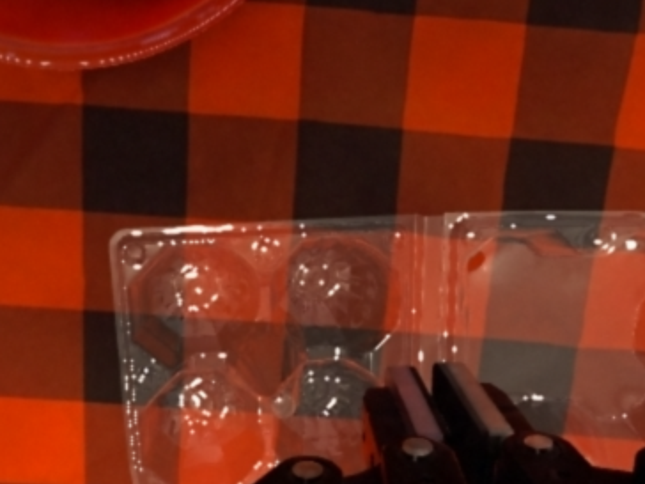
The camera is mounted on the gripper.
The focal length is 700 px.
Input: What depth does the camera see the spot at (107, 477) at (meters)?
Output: Depth: 0.291 meters.
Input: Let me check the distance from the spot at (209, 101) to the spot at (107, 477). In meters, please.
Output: About 0.165 meters apart.
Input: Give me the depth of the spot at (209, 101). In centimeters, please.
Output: I'd say 26.2 centimeters.
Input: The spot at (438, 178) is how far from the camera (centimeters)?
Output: Depth: 27.6 centimeters.
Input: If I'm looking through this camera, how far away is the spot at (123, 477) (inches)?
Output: Close to 11.5 inches.
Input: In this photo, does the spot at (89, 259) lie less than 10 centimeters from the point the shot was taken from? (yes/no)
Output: No
